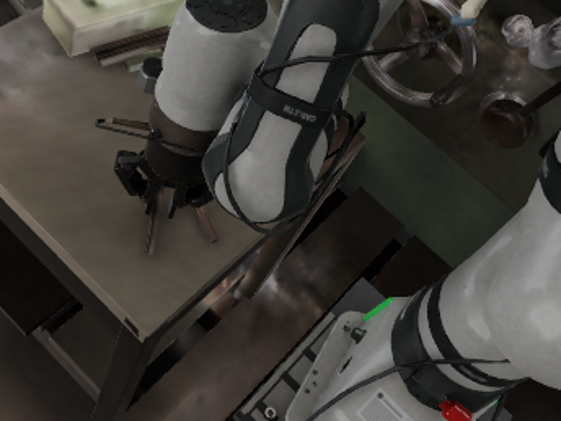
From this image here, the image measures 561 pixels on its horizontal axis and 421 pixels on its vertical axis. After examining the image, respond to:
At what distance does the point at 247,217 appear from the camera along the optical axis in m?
0.603

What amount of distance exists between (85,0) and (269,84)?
55.9 centimetres

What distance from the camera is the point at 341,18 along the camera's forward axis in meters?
0.475

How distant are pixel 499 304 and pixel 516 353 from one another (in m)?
0.032

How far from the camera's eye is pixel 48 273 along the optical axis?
128.9cm

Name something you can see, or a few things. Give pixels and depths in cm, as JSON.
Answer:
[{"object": "control lever", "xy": [496, 118], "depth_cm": 115.2}, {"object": "pale green block", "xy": [114, 10], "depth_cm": 98.1}, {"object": "handwheel", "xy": [446, 95], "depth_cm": 105.7}]

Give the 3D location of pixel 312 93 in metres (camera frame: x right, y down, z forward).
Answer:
(0.022, -0.085, 0.520)

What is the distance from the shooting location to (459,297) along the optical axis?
61.7 cm

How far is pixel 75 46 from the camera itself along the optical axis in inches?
38.51

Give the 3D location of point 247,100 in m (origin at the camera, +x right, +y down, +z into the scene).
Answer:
(-0.027, -0.086, 0.556)

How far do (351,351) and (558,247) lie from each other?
1.166 feet

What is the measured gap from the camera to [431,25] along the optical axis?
3.694 ft

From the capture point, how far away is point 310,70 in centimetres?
50.7

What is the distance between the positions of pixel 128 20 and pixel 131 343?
45.5 centimetres

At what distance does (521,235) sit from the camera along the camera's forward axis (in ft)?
1.587
